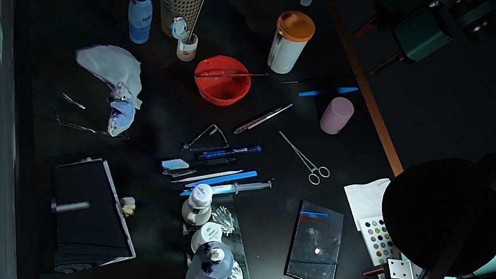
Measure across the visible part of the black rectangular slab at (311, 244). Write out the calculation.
Physical size ~ 8.4 cm
Opposite edges: (293, 240), (339, 251)
Apparent size = sqrt((339 - 293)**2 + (251 - 240)**2) = 47 px
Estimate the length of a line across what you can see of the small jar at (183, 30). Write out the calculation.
Physical size ~ 10.0 cm
Opposite edges: (180, 15), (190, 60)
Apparent size = sqrt((190 - 180)**2 + (60 - 15)**2) = 46 px
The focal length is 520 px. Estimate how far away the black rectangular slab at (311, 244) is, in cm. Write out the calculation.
Depth = focal length * physical size / apparent size = 520 * 8.4 / 47 = 92.9 cm
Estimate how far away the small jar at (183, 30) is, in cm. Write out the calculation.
Depth = focal length * physical size / apparent size = 520 * 10.0 / 46 = 113.0 cm
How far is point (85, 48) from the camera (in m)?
1.018
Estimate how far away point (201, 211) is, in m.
0.869
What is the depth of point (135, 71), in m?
1.017
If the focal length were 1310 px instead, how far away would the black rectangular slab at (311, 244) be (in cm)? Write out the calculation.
Depth = focal length * physical size / apparent size = 1310 * 8.4 / 47 = 234.1 cm
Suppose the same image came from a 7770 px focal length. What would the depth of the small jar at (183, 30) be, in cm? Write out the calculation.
Depth = focal length * physical size / apparent size = 7770 * 10.0 / 46 = 1689.1 cm
